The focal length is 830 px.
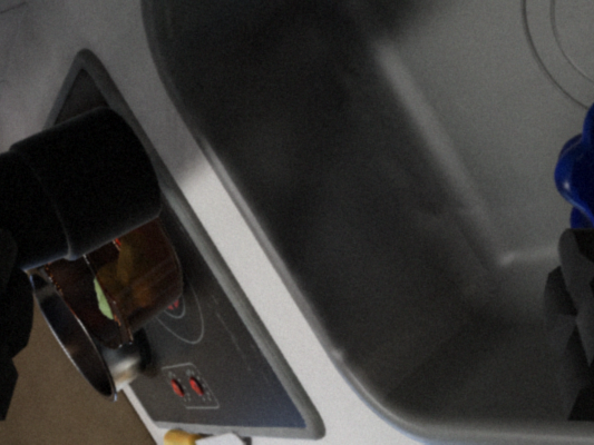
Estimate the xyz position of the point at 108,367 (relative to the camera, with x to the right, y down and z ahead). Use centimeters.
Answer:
(-10.9, 8.5, 48.4)

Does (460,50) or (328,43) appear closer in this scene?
(460,50)

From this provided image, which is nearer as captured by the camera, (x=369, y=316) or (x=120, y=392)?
(x=369, y=316)

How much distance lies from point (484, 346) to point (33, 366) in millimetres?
430

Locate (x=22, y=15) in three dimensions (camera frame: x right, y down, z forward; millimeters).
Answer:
(-127, -97, 388)

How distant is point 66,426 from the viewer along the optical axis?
0.624 m

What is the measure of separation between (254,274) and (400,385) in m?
0.077

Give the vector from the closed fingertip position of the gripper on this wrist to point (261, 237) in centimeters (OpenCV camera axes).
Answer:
(-1.1, 0.1, 18.6)

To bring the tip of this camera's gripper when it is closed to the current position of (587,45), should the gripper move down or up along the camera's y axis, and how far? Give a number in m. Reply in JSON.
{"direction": "up", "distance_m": 0.054}

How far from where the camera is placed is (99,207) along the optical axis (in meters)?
0.114

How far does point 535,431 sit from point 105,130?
0.506 ft

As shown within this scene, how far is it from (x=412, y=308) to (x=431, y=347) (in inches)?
0.62

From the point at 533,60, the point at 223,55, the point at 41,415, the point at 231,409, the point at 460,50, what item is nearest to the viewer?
the point at 533,60

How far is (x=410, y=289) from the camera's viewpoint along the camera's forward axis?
30.2cm

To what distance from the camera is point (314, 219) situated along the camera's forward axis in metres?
0.294

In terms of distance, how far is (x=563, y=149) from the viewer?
221 mm

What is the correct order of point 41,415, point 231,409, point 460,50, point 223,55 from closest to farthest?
point 460,50, point 223,55, point 231,409, point 41,415

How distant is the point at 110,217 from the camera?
116 mm

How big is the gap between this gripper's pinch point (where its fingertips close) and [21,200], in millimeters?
36

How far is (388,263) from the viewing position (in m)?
0.300

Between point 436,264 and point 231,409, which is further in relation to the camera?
point 231,409

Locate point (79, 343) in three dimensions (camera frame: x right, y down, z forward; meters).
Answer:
(-0.145, 0.081, 0.557)

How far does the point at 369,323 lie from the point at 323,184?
0.172 ft

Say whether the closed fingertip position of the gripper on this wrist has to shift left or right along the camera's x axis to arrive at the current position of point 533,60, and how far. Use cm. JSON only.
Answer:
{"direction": "right", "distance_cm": 7.2}

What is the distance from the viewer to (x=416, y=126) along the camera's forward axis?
0.302 m

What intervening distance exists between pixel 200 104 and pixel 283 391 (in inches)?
5.36

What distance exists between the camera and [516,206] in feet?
0.938
